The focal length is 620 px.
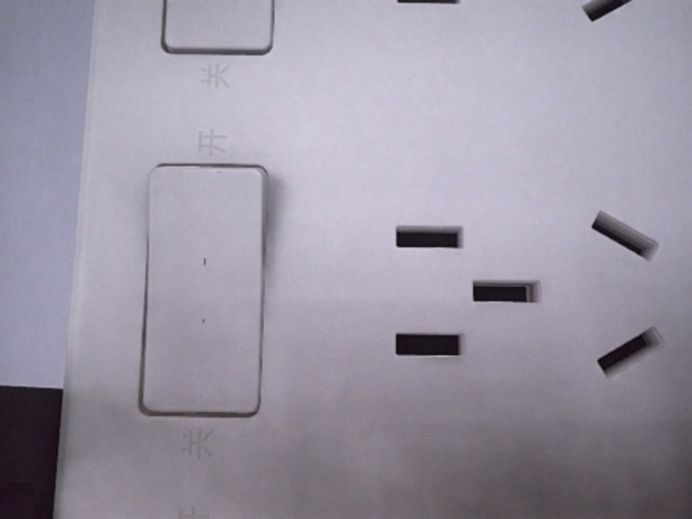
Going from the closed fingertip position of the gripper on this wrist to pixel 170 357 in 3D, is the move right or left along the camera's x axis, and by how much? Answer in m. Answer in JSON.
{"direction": "left", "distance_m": 0.030}

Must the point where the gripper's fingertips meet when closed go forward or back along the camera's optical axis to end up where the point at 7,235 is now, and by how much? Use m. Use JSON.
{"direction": "forward", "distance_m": 0.115}

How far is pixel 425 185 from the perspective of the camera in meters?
0.076

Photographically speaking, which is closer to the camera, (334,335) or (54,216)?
(334,335)

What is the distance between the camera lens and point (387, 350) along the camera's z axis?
7.3 cm

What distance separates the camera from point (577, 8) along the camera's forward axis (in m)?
0.079

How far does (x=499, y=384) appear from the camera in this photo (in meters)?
0.072

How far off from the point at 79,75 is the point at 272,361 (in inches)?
6.66

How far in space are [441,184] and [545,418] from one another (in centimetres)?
3.0

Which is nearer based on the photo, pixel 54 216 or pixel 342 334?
pixel 342 334

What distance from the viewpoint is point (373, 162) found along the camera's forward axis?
0.076 metres

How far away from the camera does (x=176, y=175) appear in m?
0.072

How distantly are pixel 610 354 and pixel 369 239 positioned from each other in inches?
1.30

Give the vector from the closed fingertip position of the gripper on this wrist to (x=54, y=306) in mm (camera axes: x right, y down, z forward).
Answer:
(-100, -10, 108)

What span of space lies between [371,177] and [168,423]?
0.037 metres

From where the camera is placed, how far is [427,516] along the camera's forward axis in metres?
0.070

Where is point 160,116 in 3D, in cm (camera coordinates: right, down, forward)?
(-2.3, -1.8, 7.7)

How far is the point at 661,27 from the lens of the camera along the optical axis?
0.079m

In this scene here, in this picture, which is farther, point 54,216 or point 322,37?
point 54,216

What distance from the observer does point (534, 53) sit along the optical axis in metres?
0.078

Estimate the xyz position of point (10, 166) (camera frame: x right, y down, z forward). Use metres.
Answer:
(-0.109, -0.030, 0.202)

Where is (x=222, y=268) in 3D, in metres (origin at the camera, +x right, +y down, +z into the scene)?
(-0.014, 0.001, 0.073)

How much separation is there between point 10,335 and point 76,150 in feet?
0.201

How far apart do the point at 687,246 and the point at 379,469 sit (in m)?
0.045

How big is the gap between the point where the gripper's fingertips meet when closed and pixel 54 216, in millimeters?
157
